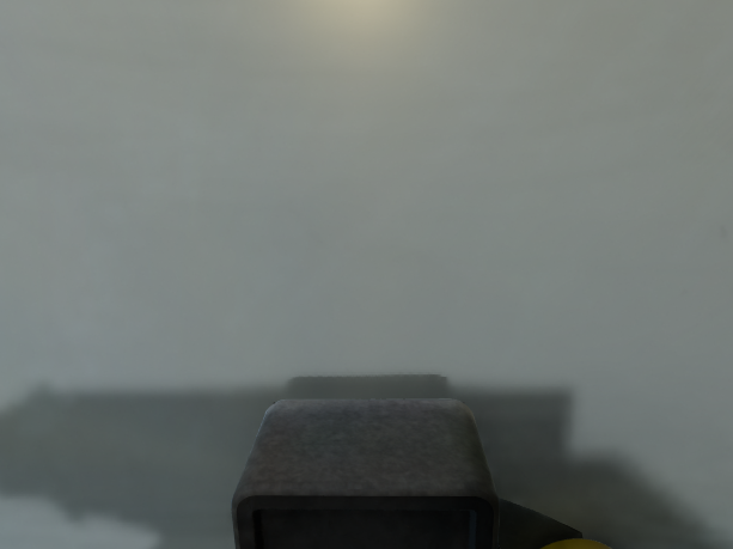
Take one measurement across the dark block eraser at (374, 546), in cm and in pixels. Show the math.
True size ≈ 4.9 cm
Opposite edges: (235, 546), (497, 546)
Size in pixels = 497 - 235 = 262 px
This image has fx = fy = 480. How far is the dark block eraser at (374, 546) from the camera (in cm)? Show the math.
Distance from the camera = focal length × true size / size in pixels = 480 × 4.9 / 262 = 9.0 cm
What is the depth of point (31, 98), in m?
0.124
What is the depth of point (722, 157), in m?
0.131
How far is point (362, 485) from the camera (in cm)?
8.8
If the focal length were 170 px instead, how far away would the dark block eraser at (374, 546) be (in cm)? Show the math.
Distance from the camera = focal length × true size / size in pixels = 170 × 4.9 / 262 = 3.2 cm
